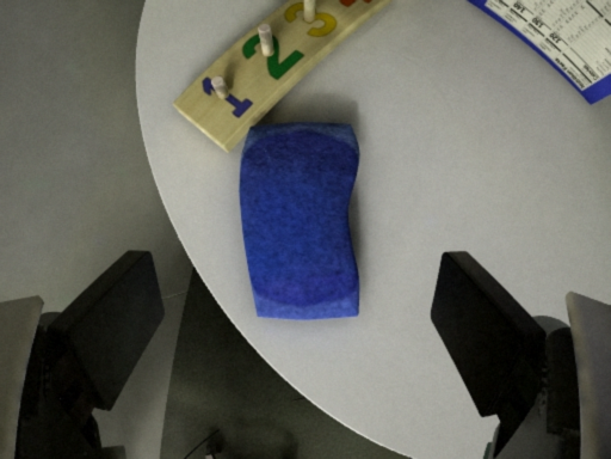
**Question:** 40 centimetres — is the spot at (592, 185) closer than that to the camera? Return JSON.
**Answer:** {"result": true}

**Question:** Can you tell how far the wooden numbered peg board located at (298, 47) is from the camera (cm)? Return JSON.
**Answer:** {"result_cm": 17.6}

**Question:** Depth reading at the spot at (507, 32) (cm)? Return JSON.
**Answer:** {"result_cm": 19.6}

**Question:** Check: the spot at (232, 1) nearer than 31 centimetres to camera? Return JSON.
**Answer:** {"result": true}

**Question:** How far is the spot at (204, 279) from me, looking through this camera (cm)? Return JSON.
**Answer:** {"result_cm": 17.8}

